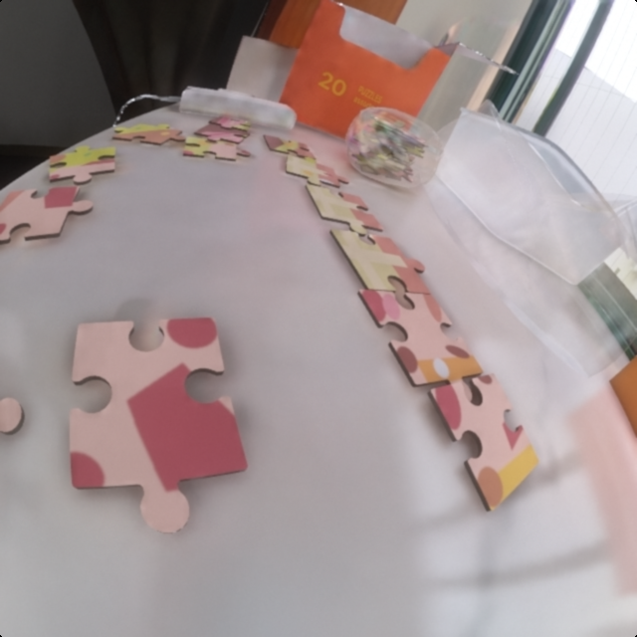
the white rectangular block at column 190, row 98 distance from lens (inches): 10.6
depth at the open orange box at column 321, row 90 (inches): 14.1
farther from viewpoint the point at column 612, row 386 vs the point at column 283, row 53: point at column 283, row 53
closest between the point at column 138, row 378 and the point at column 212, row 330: point at column 138, row 378
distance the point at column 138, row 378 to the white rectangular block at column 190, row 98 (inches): 13.6
